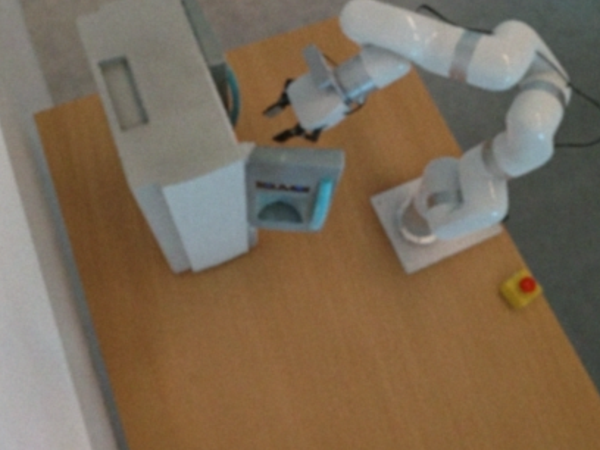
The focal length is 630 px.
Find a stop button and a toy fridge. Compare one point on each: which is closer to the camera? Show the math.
Stop button: pixel (518, 297), depth ≈ 153.7 cm
Toy fridge: pixel (218, 196), depth ≈ 114.1 cm
Comparison: 114.1 < 153.7
Closer: toy fridge
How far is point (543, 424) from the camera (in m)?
1.477
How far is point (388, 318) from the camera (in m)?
1.539
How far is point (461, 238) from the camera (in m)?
1.636
